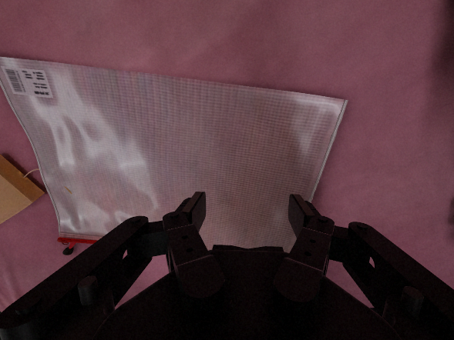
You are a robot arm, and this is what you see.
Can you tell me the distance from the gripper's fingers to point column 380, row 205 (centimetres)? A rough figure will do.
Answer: 17 cm
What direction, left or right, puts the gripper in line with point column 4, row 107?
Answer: Left
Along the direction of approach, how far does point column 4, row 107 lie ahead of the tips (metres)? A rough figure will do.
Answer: 0.08 m
